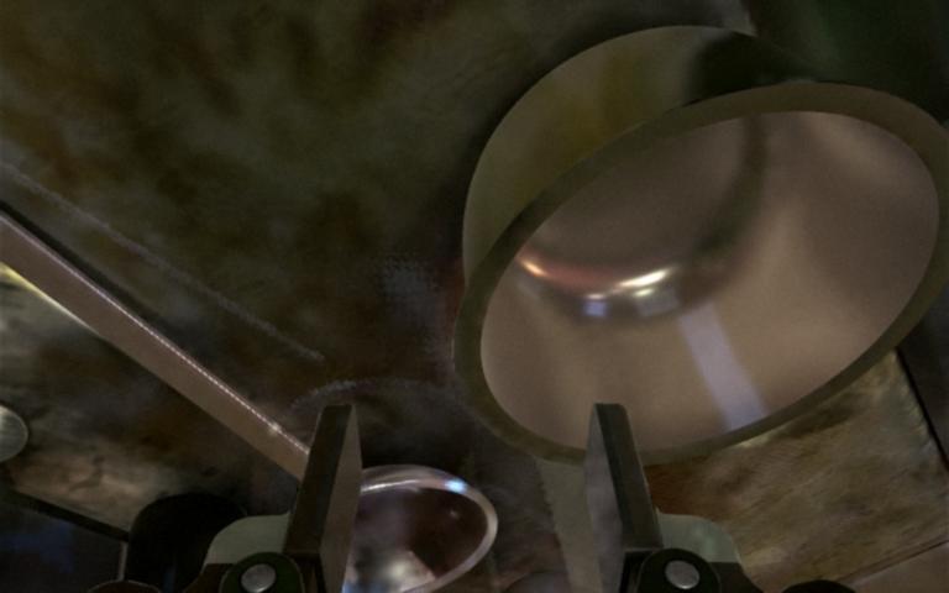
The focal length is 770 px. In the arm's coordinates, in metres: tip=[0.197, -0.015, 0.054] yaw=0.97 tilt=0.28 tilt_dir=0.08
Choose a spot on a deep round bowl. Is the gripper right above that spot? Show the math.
Deep round bowl: pixel (712, 194)
Where the gripper would land: (455, 356)
Error right in the image ≈ 0.090 m
Error up in the image ≈ -0.013 m (measured in the arm's xy plane; from this camera angle, the point appears above the landing spot)
Image right, in the arm's axes = (cos(yaw), sin(yaw)) = (cos(0.97), sin(0.97)) = (0.565, 0.825)
Image up, in the arm's axes = (-sin(yaw), cos(yaw)) = (-0.825, 0.565)
Move = error right × image right + error up × image up = 0.090 × (0.565, 0.825) + (-0.013) × (-0.825, 0.565) = (0.062, 0.067) m
Goal = tip + move = (0.197, -0.015) + (0.062, 0.067) = (0.259, 0.052) m
Length of the move = √(0.062² + 0.067²) = 0.091 m
Lined up (within 0.02 m)? 0.091 ≥ 0.02, so no
